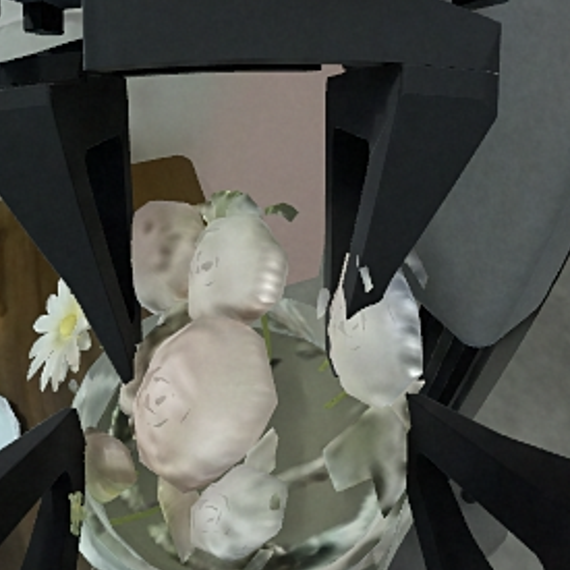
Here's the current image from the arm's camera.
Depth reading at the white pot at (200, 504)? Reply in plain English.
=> It's roughly 9.8cm from the lens.
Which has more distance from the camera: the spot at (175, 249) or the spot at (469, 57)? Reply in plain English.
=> The spot at (175, 249) lies farther out.
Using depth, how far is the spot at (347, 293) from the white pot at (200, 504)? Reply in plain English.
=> ~5.5cm
